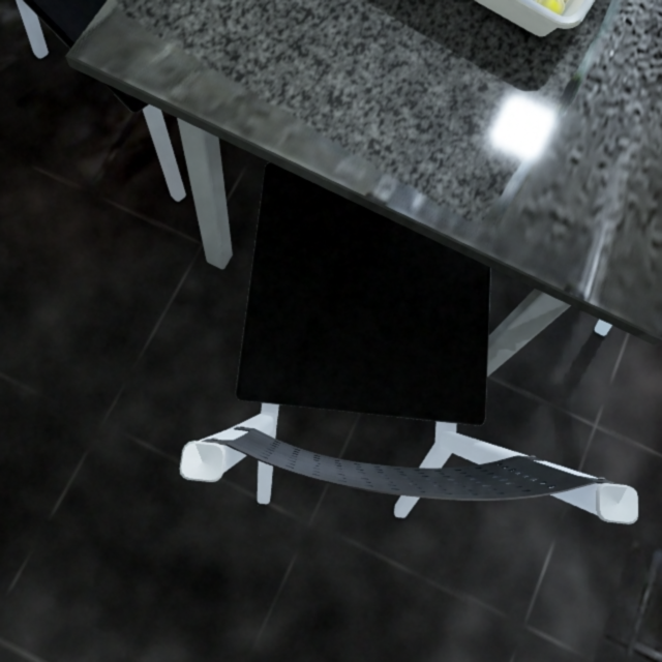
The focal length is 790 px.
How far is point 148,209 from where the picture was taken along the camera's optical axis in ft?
5.077

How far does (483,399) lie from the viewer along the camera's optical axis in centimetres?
108.4

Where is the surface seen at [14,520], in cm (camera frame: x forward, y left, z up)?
(136.5, 54.6, -32.8)

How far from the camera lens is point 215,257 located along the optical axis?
1468 mm

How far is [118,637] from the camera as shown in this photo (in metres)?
1.324

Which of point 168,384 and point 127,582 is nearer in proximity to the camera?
point 127,582

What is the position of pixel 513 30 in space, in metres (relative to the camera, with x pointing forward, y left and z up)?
(0.890, -0.206, 0.339)

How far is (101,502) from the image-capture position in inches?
54.51

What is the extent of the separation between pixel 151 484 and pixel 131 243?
464 millimetres

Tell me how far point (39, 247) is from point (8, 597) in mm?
634

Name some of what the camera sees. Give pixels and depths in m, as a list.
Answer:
- chair (325,301): 1.107 m

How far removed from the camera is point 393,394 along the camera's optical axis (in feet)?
3.531

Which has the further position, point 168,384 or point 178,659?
point 168,384

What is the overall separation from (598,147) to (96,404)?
977 millimetres

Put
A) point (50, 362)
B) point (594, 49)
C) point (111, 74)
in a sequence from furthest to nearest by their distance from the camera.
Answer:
point (50, 362)
point (594, 49)
point (111, 74)

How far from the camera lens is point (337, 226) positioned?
114.0 cm

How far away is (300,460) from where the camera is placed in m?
0.665

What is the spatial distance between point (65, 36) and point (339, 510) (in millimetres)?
900
